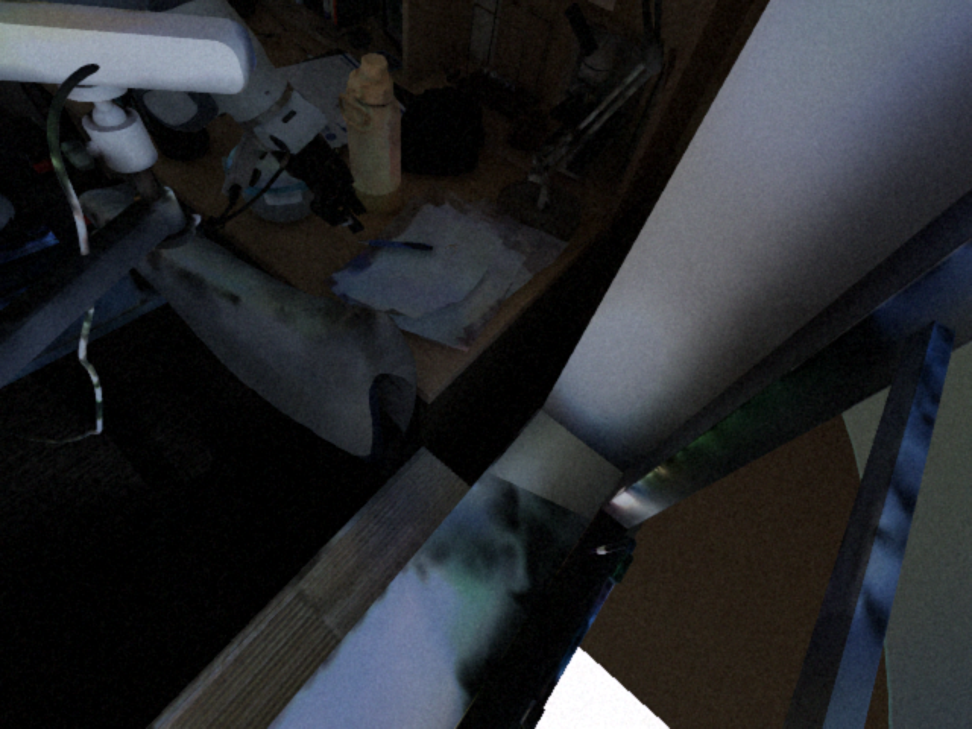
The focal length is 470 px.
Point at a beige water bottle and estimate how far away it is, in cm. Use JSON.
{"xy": [381, 145], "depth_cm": 79.5}
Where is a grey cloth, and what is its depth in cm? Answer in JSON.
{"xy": [306, 374], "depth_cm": 62.9}
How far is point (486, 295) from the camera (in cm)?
81.9
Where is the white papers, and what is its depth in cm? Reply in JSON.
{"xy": [385, 278], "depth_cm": 80.6}
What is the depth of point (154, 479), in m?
1.226
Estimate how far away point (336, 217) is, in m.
0.719
